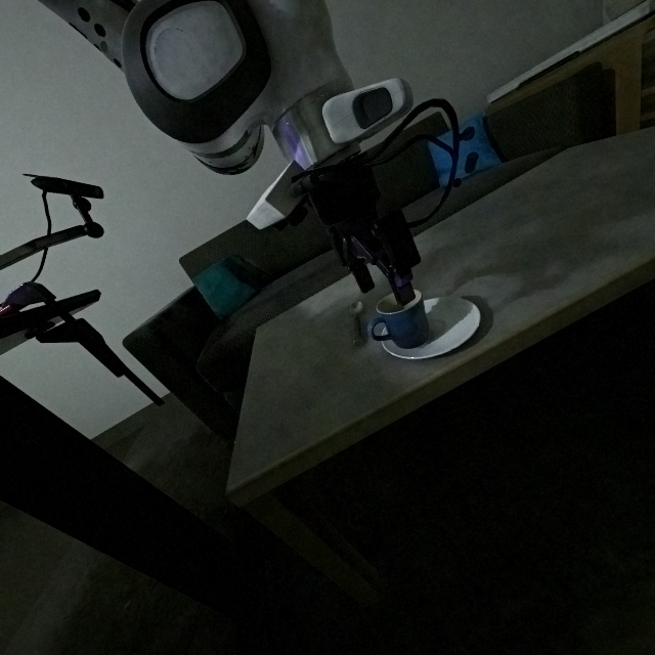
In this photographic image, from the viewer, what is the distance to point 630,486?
47.0 cm

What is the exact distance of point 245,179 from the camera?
1.397 m

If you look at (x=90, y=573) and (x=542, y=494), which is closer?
(x=542, y=494)

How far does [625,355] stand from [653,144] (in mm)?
474

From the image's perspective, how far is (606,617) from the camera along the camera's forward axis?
37.7 centimetres

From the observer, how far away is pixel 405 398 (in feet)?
1.034

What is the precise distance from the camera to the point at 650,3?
77.0 cm

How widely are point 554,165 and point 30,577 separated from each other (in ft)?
7.921

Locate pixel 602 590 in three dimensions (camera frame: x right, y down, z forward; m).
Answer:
(0.425, 0.406, 0.398)

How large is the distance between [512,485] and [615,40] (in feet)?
4.715

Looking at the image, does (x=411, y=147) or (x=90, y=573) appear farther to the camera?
(x=411, y=147)

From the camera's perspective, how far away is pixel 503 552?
0.480 m

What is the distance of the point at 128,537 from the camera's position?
1.290 ft

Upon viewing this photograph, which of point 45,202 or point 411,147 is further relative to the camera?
point 411,147

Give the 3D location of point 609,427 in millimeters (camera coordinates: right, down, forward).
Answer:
(608, 215, 554)

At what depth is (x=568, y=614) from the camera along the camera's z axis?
1.294 ft

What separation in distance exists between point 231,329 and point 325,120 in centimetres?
85.2
